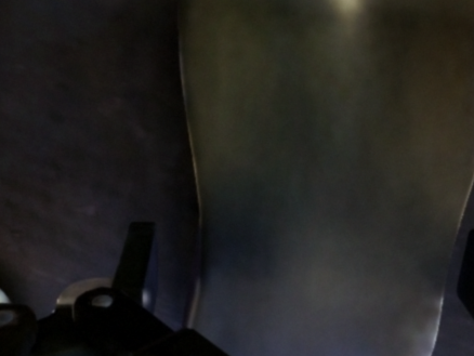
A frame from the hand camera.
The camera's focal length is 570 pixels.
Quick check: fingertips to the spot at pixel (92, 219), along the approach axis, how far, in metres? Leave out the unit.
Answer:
0.013
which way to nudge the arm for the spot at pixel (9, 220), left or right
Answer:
left
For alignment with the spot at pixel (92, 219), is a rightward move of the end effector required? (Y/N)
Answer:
N
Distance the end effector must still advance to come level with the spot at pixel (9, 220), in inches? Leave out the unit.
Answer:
0.5
